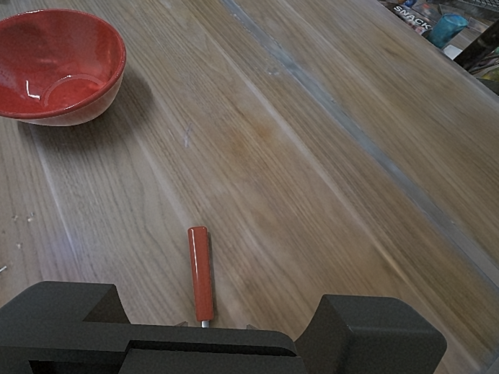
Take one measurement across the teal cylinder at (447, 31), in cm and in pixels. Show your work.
Physical size ≈ 5.5 cm
Edges: (438, 22), (453, 37)
Size in pixels = √((453 - 438)² + (37 - 22)²) = 21 px
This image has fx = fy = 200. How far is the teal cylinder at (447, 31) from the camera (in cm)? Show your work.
Distance from the camera = focal length · physical size / size in pixels = 200 · 5.5 / 21 = 52.4 cm
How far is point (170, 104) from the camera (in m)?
0.270
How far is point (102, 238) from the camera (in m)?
0.205
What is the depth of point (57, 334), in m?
0.034
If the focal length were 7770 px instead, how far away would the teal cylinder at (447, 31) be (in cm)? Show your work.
Distance from the camera = focal length · physical size / size in pixels = 7770 · 5.5 / 21 = 2035.0 cm
